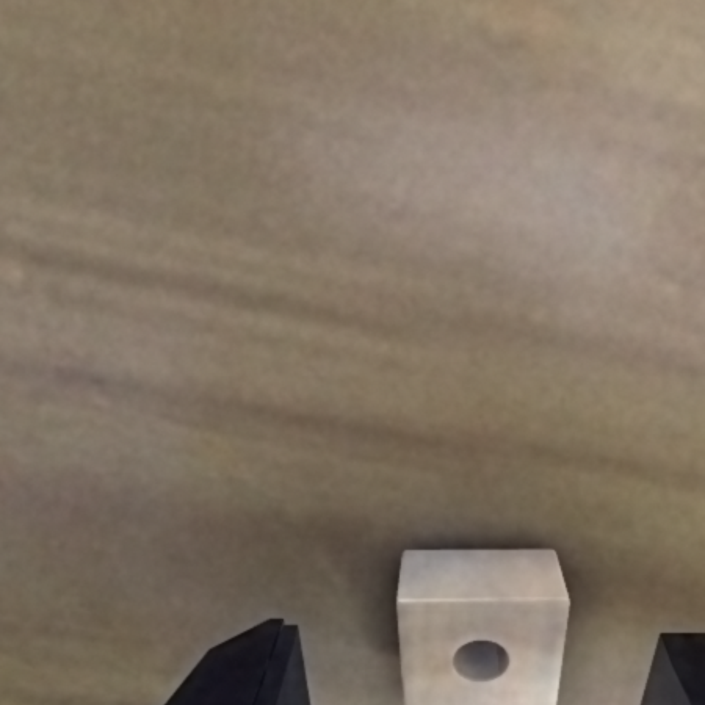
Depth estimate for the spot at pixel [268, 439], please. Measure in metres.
0.102

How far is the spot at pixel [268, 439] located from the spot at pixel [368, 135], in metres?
0.052

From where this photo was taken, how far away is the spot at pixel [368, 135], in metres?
0.085

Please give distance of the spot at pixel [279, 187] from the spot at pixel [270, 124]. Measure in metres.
0.008

